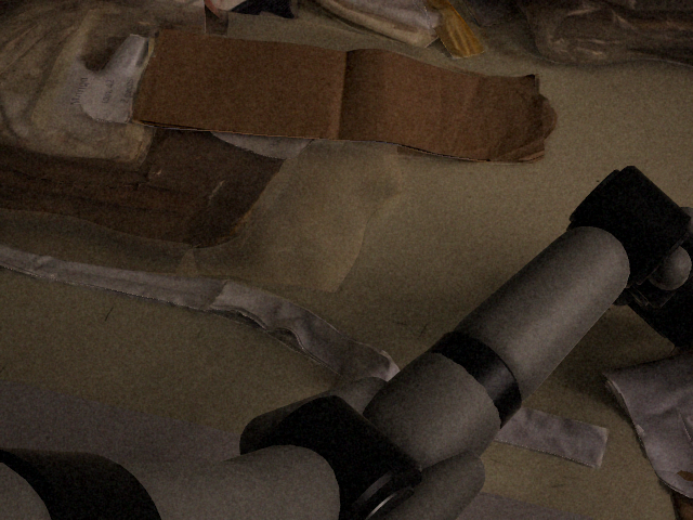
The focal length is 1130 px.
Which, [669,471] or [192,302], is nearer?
[669,471]

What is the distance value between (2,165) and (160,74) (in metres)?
0.193

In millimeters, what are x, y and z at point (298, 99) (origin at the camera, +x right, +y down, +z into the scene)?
(-51, -171, 1201)

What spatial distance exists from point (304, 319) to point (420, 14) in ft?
1.554

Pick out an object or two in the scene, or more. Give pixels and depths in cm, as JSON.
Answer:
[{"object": "narrow white fabric strip", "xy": [287, 319], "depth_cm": 102.9}]

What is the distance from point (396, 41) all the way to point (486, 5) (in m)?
0.125

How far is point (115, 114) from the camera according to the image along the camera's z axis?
1.168m

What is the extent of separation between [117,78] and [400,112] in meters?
0.303

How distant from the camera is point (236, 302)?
1.039 metres

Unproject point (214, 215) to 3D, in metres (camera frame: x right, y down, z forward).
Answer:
(-0.125, -0.043, 1.075)

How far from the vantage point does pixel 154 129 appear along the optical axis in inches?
46.78

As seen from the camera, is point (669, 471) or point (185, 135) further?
point (185, 135)

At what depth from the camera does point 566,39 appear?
49.34 inches

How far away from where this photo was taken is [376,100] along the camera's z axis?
3.964 feet

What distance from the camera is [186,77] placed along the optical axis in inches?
47.71

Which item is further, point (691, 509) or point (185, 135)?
point (185, 135)

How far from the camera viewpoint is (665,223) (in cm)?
71.3

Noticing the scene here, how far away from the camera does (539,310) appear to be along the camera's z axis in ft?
2.213
